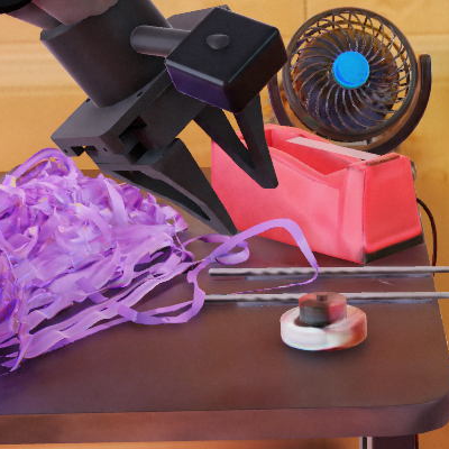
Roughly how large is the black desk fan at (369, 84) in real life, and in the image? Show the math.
Physical span ~ 12.1 cm
Opposite edges: (287, 43), (424, 112)
Apparent span = sqrt((424 - 287)**2 + (112 - 43)**2) = 153 px
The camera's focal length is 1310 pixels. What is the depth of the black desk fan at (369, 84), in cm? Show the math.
Distance = focal length * physical span / apparent span = 1310 * 12.1 / 153 = 103.6 cm
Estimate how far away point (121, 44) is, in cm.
64.9
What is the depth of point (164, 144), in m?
0.658
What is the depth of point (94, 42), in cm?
64.6
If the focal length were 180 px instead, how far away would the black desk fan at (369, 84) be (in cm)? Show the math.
Distance = focal length * physical span / apparent span = 180 * 12.1 / 153 = 14.2 cm
